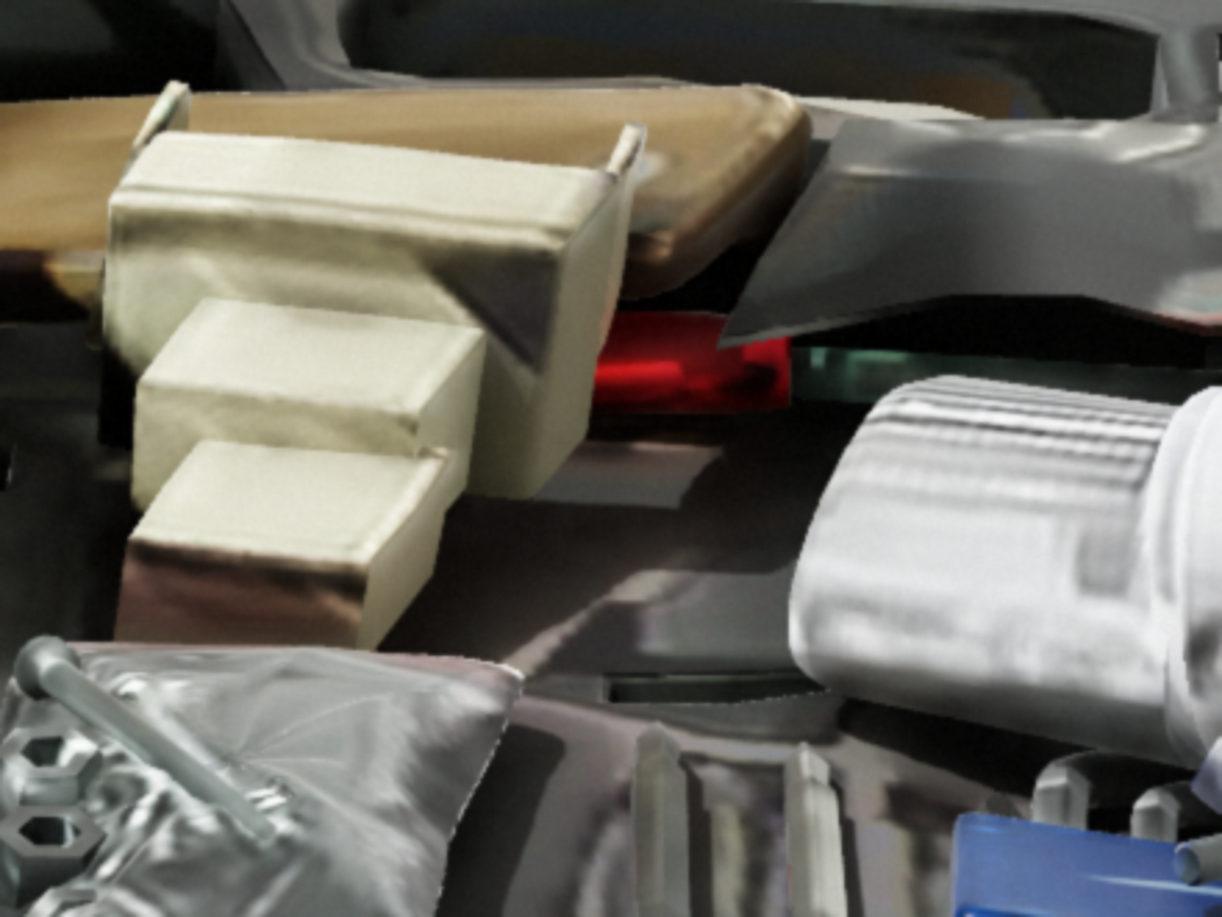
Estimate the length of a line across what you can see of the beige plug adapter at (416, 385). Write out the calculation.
Real span ≈ 5.1 cm
Endpoints: (100, 357), (591, 401)
Apparent span = √((591 − 100)² + (401 − 357)²) = 493 px
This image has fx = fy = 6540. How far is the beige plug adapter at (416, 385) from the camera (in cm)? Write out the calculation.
Distance from the camera = focal length × real span ÷ apparent span = 6540 × 5.1 ÷ 493 = 67.7 cm
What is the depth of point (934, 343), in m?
0.720
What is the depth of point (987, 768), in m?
0.637
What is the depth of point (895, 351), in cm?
72.1
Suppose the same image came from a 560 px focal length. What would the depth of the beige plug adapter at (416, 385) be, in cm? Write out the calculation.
Distance from the camera = focal length × real span ÷ apparent span = 560 × 5.1 ÷ 493 = 5.8 cm
